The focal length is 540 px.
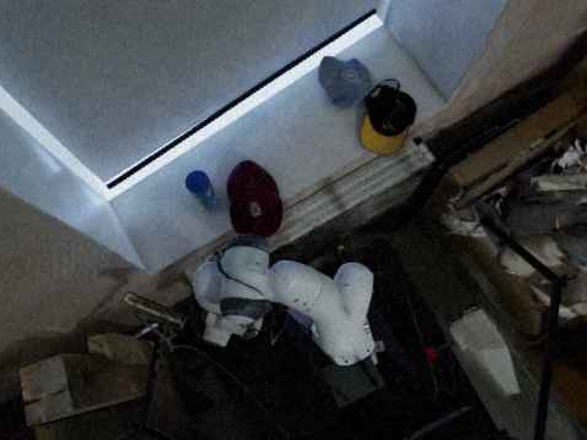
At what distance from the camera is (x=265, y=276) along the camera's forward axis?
49.38 inches

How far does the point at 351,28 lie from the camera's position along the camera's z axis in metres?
2.025

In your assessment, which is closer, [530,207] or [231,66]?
[231,66]

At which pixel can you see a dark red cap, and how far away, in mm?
(248, 194), 1810 mm

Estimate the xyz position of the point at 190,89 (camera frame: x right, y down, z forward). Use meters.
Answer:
(-0.330, -0.416, 1.695)

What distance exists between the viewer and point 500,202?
7.447 feet

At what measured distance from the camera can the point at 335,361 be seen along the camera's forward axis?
68.65 inches

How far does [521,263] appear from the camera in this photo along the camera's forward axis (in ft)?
6.445

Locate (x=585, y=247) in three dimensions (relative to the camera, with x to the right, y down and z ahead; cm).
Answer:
(103.0, 9.8, 198.1)

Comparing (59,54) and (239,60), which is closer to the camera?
(59,54)

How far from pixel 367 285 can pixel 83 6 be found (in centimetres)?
96.8

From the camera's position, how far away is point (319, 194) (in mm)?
2099

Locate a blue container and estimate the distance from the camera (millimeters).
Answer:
[204, 203], 1812 millimeters

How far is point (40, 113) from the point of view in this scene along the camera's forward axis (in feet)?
4.530

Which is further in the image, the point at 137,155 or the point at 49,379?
the point at 137,155

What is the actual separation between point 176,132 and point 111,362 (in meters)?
0.907

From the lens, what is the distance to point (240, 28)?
1582 millimetres

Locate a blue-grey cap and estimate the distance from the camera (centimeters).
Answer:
(341,82), 197.2 centimeters

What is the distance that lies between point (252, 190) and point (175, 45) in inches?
21.47

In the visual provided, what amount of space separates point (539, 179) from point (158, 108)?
142.2cm
